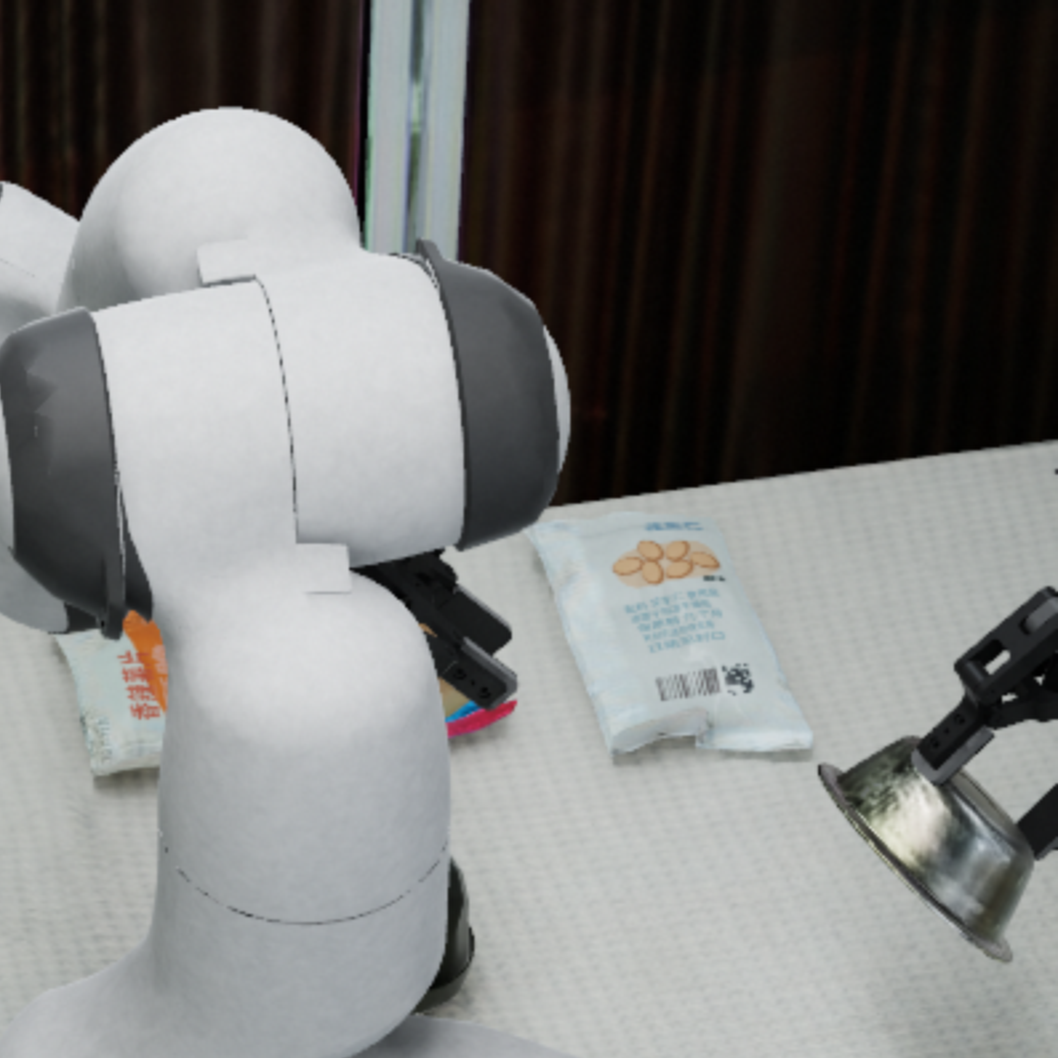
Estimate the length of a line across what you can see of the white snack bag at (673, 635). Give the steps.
Actual span ≈ 10.1 cm
Opposite edges: (581, 671), (751, 606)
Apparent span = √((751 - 581)² + (671 - 606)²) = 182 px
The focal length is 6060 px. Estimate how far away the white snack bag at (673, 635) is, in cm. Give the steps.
Distance = focal length · actual span / apparent span = 6060 · 10.1 / 182 = 336.3 cm
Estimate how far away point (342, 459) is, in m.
2.19
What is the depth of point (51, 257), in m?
2.63
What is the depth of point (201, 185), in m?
2.27
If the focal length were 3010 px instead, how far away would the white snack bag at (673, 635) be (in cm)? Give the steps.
Distance = focal length · actual span / apparent span = 3010 · 10.1 / 182 = 167.0 cm
